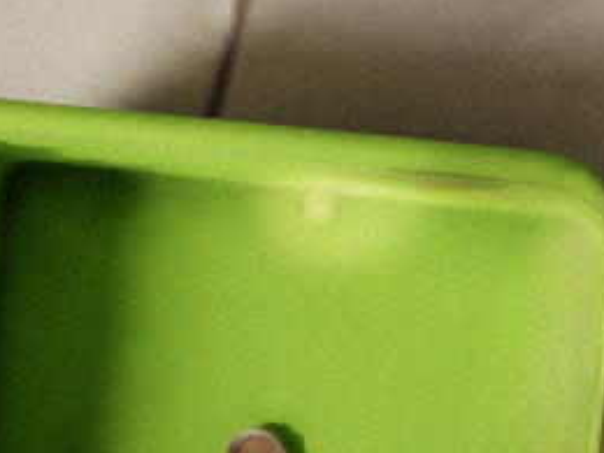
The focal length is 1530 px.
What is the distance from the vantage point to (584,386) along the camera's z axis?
0.250m

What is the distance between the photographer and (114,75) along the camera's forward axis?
0.273m

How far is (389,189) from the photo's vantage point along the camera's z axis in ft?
0.781

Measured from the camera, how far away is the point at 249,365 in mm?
264

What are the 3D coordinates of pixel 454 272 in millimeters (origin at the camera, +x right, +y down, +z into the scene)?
(25, 8, 255)

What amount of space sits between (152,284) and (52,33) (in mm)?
50

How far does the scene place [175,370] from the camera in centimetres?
26.7

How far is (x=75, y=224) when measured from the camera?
27.2 cm

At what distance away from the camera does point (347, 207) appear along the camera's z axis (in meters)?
0.259

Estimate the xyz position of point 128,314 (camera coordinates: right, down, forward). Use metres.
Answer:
(-0.030, 0.016, 0.269)

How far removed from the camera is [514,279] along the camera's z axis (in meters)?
0.253

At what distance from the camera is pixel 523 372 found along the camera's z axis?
252 mm

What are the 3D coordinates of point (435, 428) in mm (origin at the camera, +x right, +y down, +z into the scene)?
(22, 33, 256)
